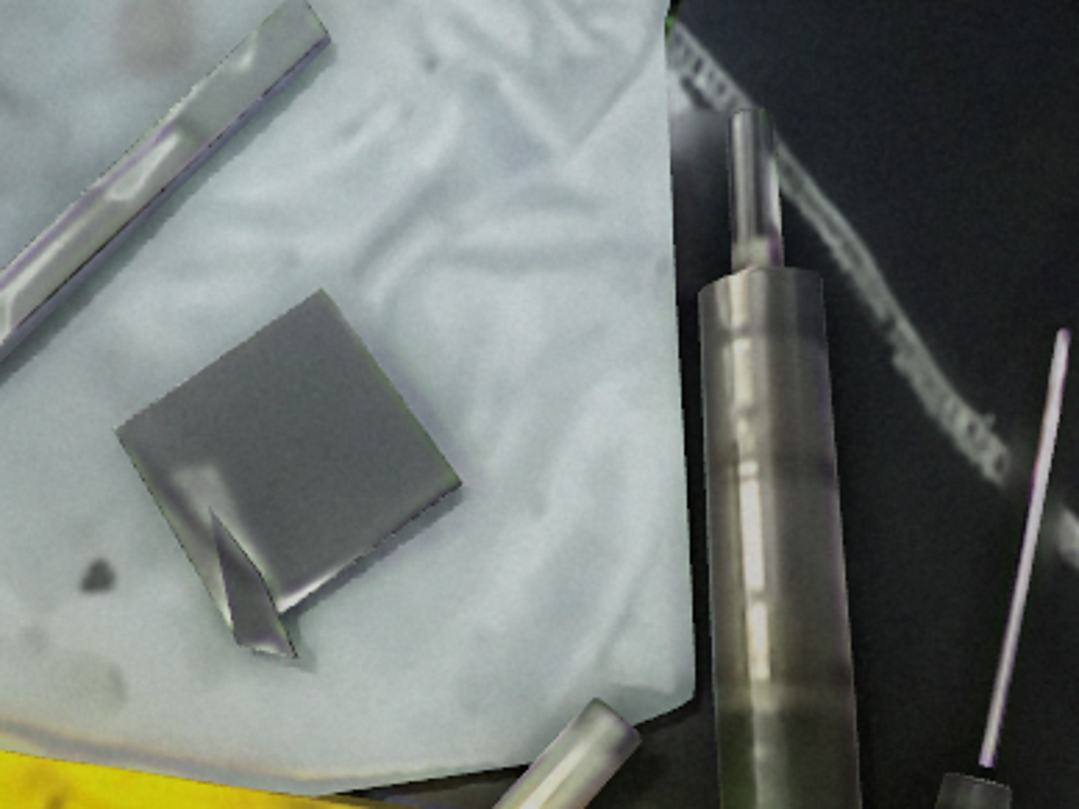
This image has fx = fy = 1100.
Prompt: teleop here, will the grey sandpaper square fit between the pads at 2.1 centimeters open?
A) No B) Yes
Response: A)

